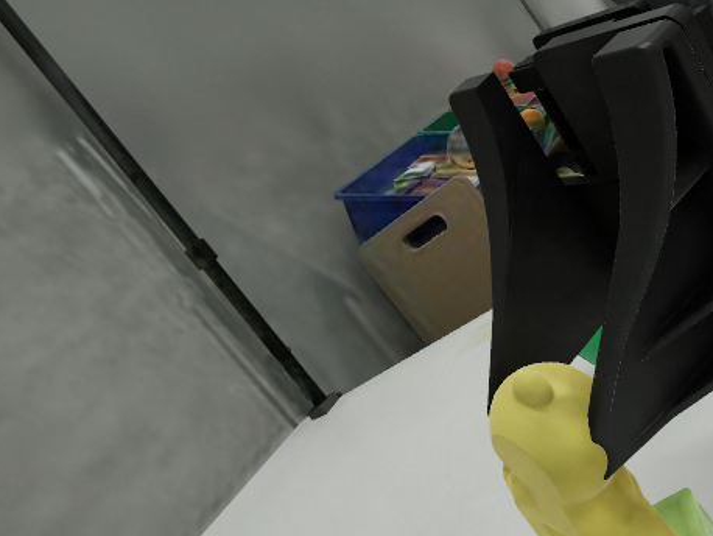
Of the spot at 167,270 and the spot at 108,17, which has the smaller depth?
The spot at 167,270.
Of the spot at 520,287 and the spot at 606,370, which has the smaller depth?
The spot at 606,370.
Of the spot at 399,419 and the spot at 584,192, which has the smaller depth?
The spot at 584,192.
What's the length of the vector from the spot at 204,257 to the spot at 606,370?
About 98.0 centimetres.
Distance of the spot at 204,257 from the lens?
About 115.2 centimetres.
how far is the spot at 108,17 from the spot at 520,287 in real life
About 149.9 centimetres.
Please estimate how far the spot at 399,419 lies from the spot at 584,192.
About 61.4 centimetres.
